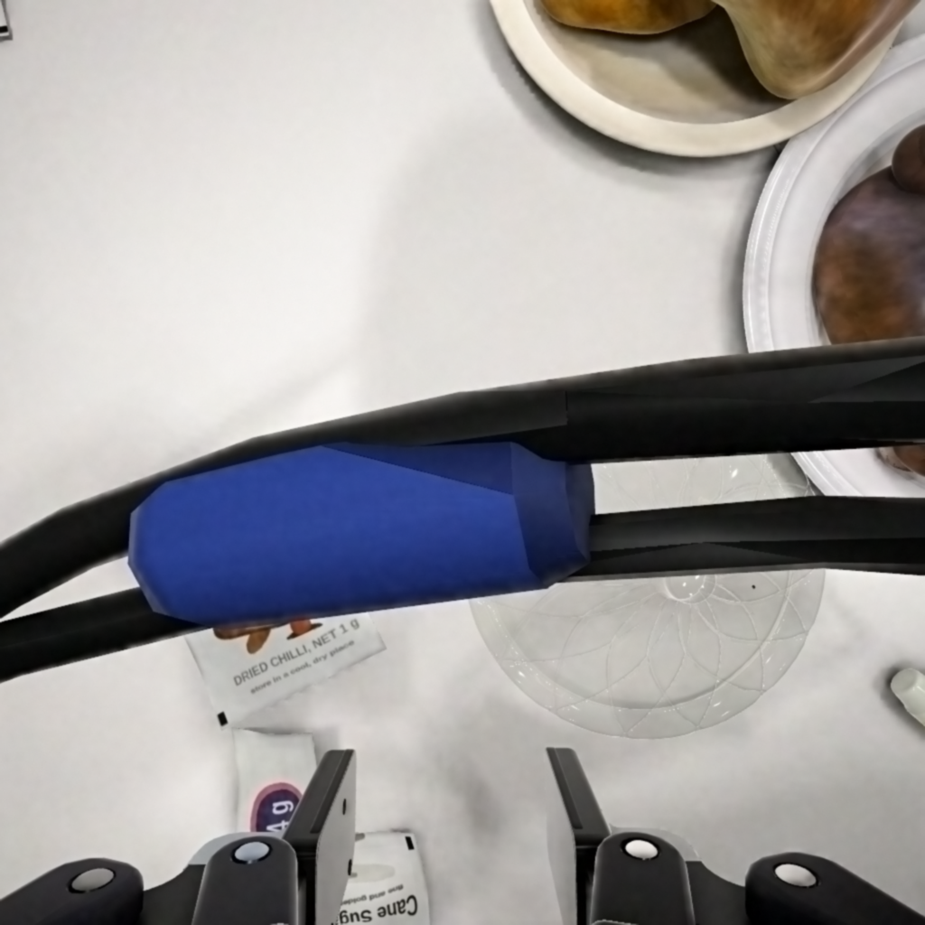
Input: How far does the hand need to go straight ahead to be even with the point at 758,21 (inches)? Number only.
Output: 1.6
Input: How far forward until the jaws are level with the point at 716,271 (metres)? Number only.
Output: 0.095
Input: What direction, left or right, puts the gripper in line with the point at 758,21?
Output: right
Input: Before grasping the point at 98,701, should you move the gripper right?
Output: no
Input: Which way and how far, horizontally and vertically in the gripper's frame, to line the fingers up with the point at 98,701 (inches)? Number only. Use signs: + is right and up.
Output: -5.0, -0.5
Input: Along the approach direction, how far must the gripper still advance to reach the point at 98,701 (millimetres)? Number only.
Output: 99
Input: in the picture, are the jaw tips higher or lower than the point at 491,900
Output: higher
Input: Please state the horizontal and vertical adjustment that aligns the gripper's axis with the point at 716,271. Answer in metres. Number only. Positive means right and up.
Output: 0.093, 0.140
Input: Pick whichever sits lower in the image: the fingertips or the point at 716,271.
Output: the fingertips
